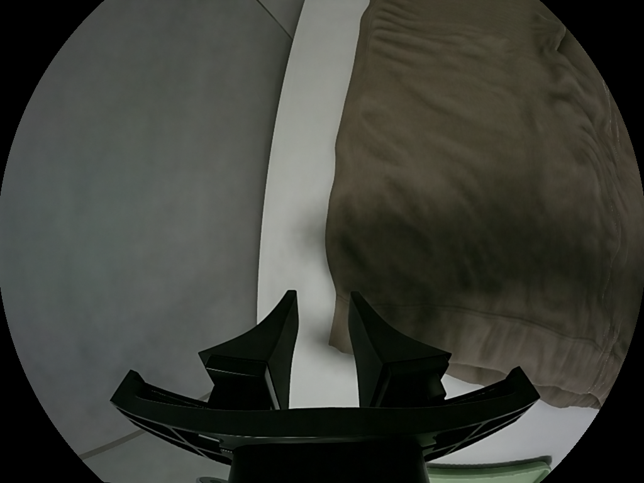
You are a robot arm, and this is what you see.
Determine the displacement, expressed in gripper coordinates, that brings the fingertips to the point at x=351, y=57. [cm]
right: 2.7 cm, up: 18.8 cm, forward: 10.6 cm
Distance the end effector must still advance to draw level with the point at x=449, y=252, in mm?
14 mm
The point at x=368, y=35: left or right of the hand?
right
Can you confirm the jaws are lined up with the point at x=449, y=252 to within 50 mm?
no
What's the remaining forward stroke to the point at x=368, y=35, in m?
0.098 m
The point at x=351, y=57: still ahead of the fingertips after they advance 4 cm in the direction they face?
yes
